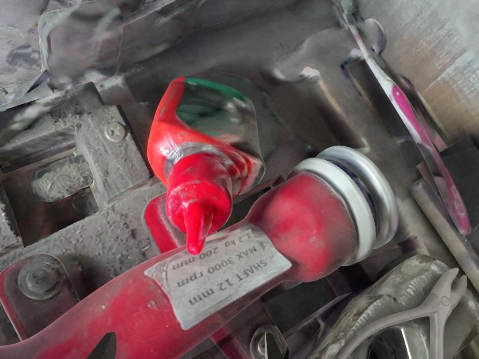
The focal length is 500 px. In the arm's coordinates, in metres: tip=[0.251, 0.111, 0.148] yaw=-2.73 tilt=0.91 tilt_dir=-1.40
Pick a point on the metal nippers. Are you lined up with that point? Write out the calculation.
Metal nippers: at (439, 295)
Spot straight below the gripper: (157, 350)
Gap right in the picture: about 0.133 m
Gap up in the picture: about 0.027 m
Picture right, in the arm's axes = (cos(yaw), sin(yaw)) = (cos(-2.73), sin(-2.73)) = (-0.916, -0.400)
Picture up, in the arm's axes = (-sin(yaw), cos(yaw)) = (0.400, -0.916)
Move = gap right * picture right + gap up * picture up = 0.133 * (-0.916, -0.400) + 0.027 * (0.400, -0.916) = (-0.111, -0.078) m
Goal = tip + move = (0.251, 0.111) + (-0.111, -0.078) = (0.140, 0.033) m
Distance to move = sqrt((-0.111)^2 + (-0.078)^2) = 0.136 m
Lined up (within 0.02 m)? 0.136 >= 0.02, so no
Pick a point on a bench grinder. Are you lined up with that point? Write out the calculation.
Bench grinder: at (348, 158)
Spot straight below the gripper: (157, 350)
Gap right in the picture: about 0.083 m
Gap up in the picture: about 0.086 m
Picture right, in the arm's axes = (cos(yaw), sin(yaw)) = (cos(-2.73), sin(-2.73)) = (-0.916, -0.400)
Picture up, in the arm's axes = (-sin(yaw), cos(yaw)) = (0.400, -0.916)
Move = gap right * picture right + gap up * picture up = 0.083 * (-0.916, -0.400) + 0.086 * (0.400, -0.916) = (-0.042, -0.112) m
Goal = tip + move = (0.251, 0.111) + (-0.042, -0.112) = (0.209, -0.001) m
Distance to move = sqrt((-0.042)^2 + (-0.112)^2) = 0.120 m
Lined up (within 0.02 m)? 0.120 >= 0.02, so no
